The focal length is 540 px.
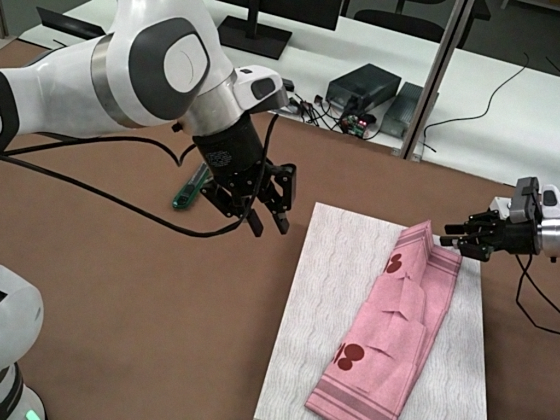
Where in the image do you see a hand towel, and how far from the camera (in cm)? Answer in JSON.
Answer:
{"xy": [375, 344], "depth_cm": 91.2}

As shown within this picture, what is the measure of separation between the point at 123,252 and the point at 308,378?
46.2 centimetres

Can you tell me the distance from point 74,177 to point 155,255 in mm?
295

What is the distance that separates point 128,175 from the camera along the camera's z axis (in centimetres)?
125.5

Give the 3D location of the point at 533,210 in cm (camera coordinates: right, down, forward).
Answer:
(44.4, 0.1, 94.7)

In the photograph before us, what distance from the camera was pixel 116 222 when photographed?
3.758ft

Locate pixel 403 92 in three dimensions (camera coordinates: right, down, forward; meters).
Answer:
(0.363, -0.345, 1.592)

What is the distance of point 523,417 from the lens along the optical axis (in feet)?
3.16

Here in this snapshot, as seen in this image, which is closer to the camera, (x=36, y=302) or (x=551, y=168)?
(x=36, y=302)

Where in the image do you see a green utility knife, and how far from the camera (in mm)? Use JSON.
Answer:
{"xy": [194, 183], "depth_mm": 1243}

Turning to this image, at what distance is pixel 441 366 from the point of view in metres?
0.93

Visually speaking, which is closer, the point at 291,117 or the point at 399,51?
the point at 291,117

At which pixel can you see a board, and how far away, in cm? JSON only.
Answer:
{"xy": [323, 273], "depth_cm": 103.6}

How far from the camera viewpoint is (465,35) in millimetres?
2577

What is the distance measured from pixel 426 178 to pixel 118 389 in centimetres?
91.4

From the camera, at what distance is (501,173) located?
4.885ft

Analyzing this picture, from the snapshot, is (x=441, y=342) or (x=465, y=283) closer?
(x=441, y=342)

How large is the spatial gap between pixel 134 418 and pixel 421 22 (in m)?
2.46

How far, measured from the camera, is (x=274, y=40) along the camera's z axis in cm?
180.7

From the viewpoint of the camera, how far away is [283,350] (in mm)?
903
